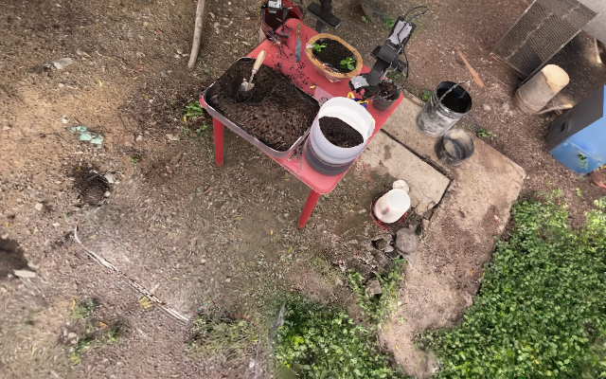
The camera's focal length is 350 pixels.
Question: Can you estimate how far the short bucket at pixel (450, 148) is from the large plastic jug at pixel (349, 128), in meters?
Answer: 1.44 m

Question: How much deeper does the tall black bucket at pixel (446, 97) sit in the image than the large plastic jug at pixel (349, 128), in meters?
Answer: 0.94 m

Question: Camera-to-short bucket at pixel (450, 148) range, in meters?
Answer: 2.73 m

